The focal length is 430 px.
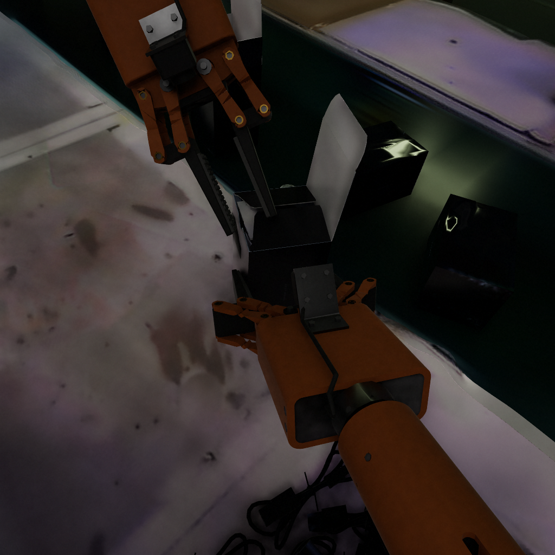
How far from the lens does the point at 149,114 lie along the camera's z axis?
0.31m

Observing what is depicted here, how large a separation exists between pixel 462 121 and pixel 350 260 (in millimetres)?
380

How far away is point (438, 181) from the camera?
0.60 metres

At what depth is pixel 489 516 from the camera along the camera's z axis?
15.8 cm

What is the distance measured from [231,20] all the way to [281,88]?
0.635 ft

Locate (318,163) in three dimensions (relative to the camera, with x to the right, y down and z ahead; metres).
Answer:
(0.034, -0.094, 0.358)

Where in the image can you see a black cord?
[334,524]

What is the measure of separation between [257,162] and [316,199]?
0.07 meters

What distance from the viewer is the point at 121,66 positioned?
0.29m

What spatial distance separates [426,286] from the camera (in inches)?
16.90

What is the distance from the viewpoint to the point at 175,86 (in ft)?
0.99

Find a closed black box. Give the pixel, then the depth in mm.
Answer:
(453, 269), 405 mm

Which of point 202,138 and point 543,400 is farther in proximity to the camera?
point 202,138

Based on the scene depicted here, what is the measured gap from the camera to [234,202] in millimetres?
372

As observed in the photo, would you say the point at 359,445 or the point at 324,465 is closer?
the point at 359,445

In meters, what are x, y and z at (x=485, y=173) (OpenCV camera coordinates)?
(0.299, -0.150, 0.619)

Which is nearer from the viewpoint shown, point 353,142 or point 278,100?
point 353,142

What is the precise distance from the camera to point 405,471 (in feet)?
0.58

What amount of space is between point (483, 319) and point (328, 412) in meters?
0.28
